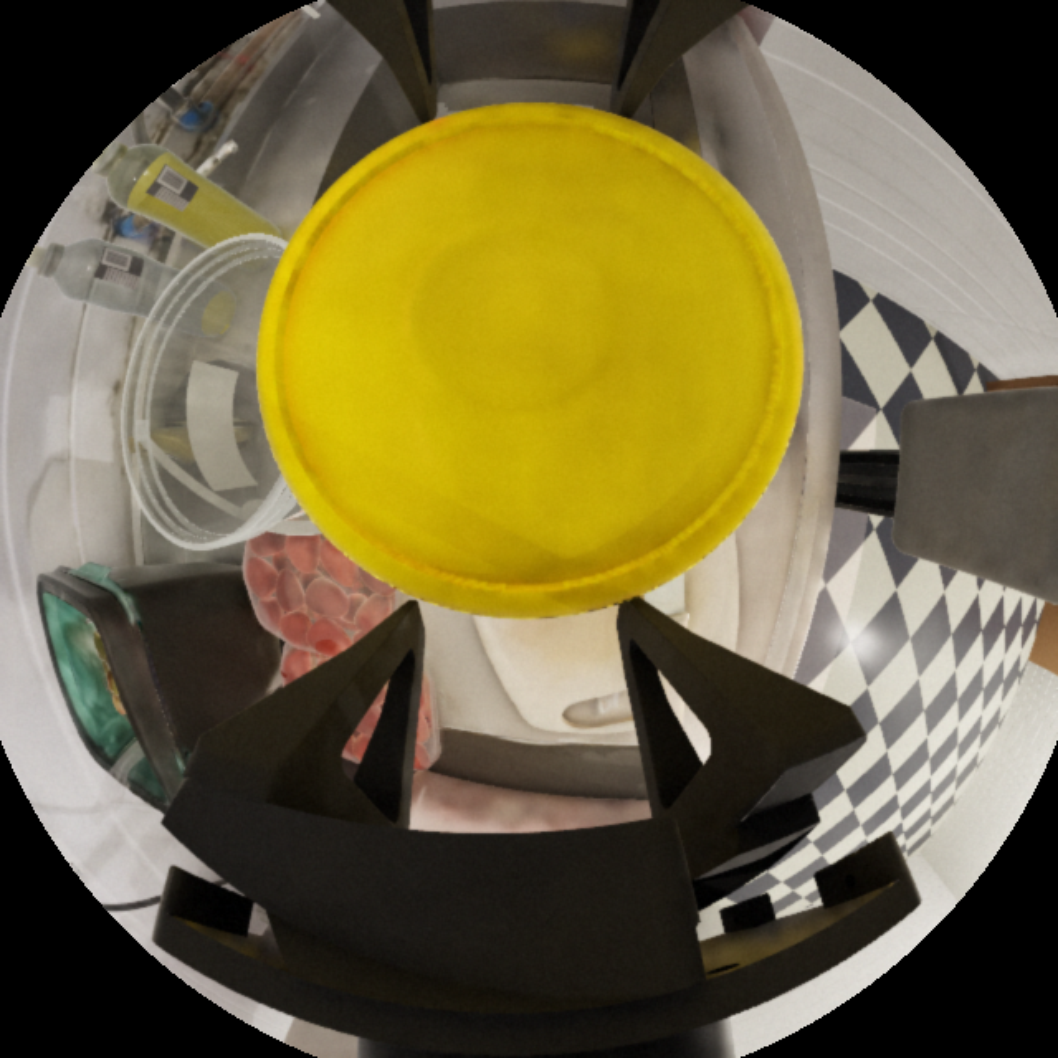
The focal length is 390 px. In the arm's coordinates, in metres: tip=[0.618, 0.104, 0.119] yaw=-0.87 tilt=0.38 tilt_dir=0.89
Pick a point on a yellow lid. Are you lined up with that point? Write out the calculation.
Yellow lid: pixel (505, 445)
Where the gripper would land: (535, 524)
Error right in the image ≈ -0.001 m
Error up in the image ≈ 0.048 m
Image right, in the arm's axes = (cos(yaw), sin(yaw)) = (cos(-0.87), sin(-0.87)) = (0.645, -0.764)
Image up, in the arm's axes = (-sin(yaw), cos(yaw)) = (0.764, 0.645)
Move = error right × image right + error up × image up = -0.001 × (0.645, -0.764) + 0.048 × (0.764, 0.645) = (0.036, 0.032) m
New position = tip + move = (0.618, 0.104) + (0.036, 0.032) = (0.654, 0.136) m
Length of the move = √(0.036² + 0.032²) = 0.048 m
Lined up (within 0.02 m)? 0.048 ≥ 0.02, so no
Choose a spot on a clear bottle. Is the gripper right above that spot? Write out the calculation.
Clear bottle: pixel (162, 276)
Where the gripper would land: (535, 524)
Error right in the image ≈ -0.312 m
Error up in the image ≈ 0.244 m
Image right, in the arm's axes = (cos(yaw), sin(yaw)) = (cos(-0.87), sin(-0.87)) = (0.645, -0.764)
Image up, in the arm's axes = (-sin(yaw), cos(yaw)) = (0.764, 0.645)
Move = error right × image right + error up × image up = -0.312 × (0.645, -0.764) + 0.244 × (0.764, 0.645) = (-0.015, 0.396) m
New position = tip + move = (0.618, 0.104) + (-0.015, 0.396) = (0.603, 0.500) m
Length of the move = √((-0.015)² + 0.396²) = 0.396 m
Lined up (within 0.02 m)? 0.396 ≥ 0.02, so no
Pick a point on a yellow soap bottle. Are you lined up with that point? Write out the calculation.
Yellow soap bottle: pixel (204, 227)
Where the gripper would land: (535, 524)
Error right in the image ≈ -0.272 m
Error up in the image ≈ 0.283 m
Image right, in the arm's axes = (cos(yaw), sin(yaw)) = (cos(-0.87), sin(-0.87)) = (0.645, -0.764)
Image up, in the arm's axes = (-sin(yaw), cos(yaw)) = (0.764, 0.645)
Move = error right × image right + error up × image up = -0.272 × (0.645, -0.764) + 0.283 × (0.764, 0.645) = (0.041, 0.390) m
New position = tip + move = (0.618, 0.104) + (0.041, 0.390) = (0.659, 0.494) m
Length of the move = √(0.041² + 0.390²) = 0.392 m
Lined up (within 0.02 m)? 0.392 ≥ 0.02, so no
